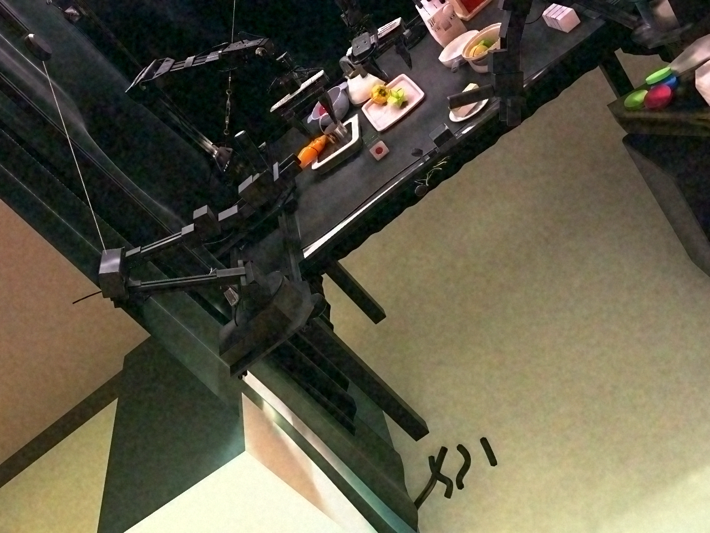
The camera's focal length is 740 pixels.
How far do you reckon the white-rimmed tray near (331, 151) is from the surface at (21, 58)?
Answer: 74 centimeters
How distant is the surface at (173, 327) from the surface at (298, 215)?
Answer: 48 centimeters
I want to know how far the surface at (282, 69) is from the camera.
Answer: 164 centimeters
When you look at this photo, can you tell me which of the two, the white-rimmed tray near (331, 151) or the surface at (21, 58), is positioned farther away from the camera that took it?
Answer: the white-rimmed tray near (331, 151)
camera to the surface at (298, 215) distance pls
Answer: 185 centimeters
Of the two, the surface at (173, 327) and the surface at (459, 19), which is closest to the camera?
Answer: the surface at (173, 327)
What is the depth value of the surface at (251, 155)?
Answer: 136 centimeters
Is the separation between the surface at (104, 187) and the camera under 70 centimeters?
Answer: nope
